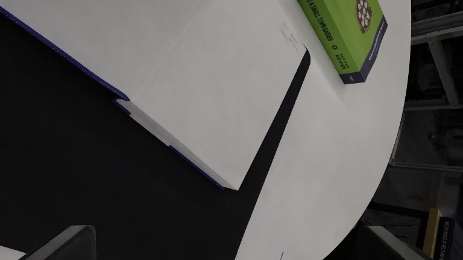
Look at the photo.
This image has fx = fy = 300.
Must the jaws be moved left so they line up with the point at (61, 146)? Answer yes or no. Yes.
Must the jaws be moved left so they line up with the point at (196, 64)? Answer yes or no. Yes.
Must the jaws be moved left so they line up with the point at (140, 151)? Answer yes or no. Yes.
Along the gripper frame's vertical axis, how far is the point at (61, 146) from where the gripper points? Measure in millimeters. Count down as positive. -10
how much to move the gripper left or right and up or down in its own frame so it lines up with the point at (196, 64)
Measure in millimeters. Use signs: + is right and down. (-37, -93)
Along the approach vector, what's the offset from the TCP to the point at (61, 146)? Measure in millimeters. 164
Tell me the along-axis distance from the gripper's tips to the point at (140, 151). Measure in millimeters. 213
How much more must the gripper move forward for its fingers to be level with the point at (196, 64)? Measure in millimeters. 226
